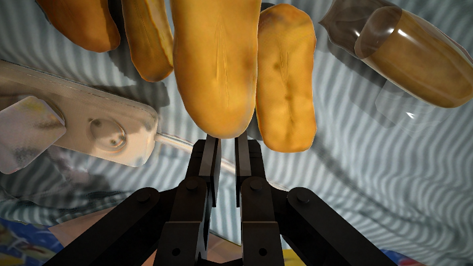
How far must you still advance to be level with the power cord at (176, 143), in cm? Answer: Roughly 8.0 centimetres
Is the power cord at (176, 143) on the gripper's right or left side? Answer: Left
